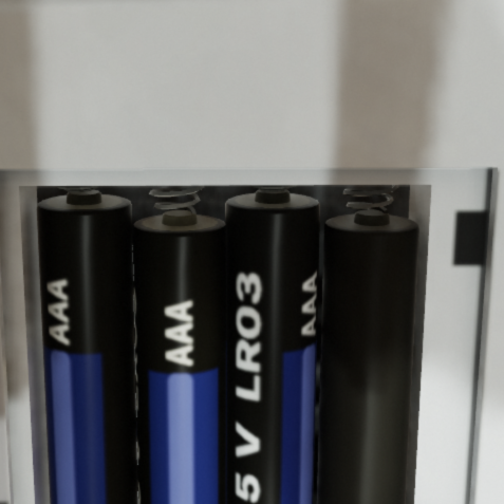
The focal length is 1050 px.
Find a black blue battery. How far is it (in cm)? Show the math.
Pixel: (92, 253)
Opposite edges: (44, 380), (134, 378)
Apparent span = √((134 - 44)² + (380 - 378)²) = 90 px
Physical span ≈ 1.0 cm
Depth = focal length · physical span / apparent span = 1050 · 1.0 / 90 = 11.7 cm
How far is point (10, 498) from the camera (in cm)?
11.7
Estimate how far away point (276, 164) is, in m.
0.11
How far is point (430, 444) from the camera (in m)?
0.12
